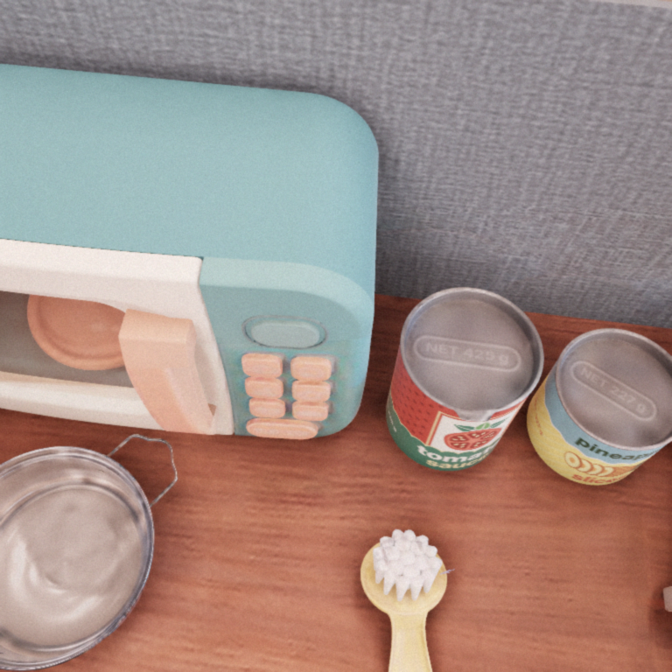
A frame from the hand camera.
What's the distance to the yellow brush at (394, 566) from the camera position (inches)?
Maybe 12.6 inches.
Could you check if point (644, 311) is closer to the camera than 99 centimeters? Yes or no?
Yes
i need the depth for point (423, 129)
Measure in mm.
Around 318 millimeters.
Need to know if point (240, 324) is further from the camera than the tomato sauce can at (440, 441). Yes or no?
No
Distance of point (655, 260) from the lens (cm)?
Estimated at 38.0 centimeters.
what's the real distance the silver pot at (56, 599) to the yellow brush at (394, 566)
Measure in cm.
About 16.4 centimeters.
